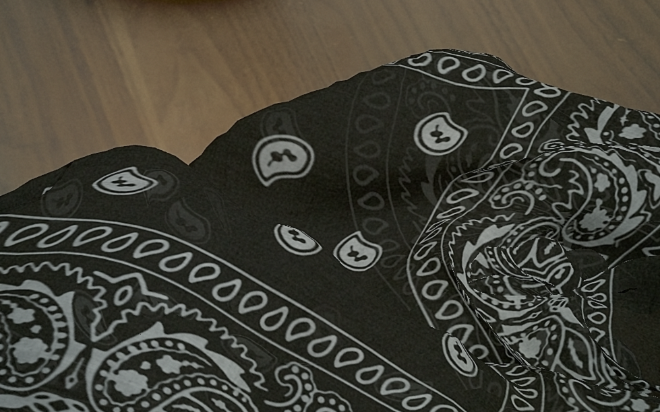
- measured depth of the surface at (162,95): 1050 millimetres
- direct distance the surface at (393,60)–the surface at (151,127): 111 millimetres
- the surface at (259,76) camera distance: 1066 millimetres
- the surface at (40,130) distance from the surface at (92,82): 39 millimetres
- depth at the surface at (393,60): 1081 millimetres
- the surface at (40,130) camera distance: 1027 millimetres
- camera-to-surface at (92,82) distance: 1055 millimetres
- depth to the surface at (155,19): 1095 millimetres
